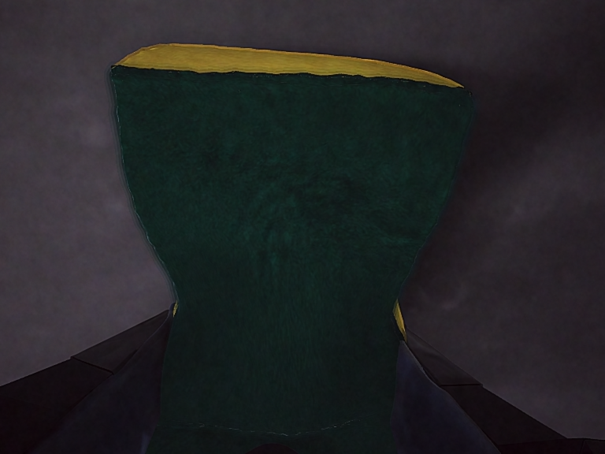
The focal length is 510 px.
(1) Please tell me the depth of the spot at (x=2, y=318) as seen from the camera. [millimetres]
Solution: 167 mm
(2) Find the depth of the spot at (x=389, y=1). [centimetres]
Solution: 13.2 cm
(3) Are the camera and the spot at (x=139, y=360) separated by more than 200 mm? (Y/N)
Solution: N
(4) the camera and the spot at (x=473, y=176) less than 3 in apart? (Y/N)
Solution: N
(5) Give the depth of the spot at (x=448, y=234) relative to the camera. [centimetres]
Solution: 15.3 cm
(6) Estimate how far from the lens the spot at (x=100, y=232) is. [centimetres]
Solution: 15.6 cm
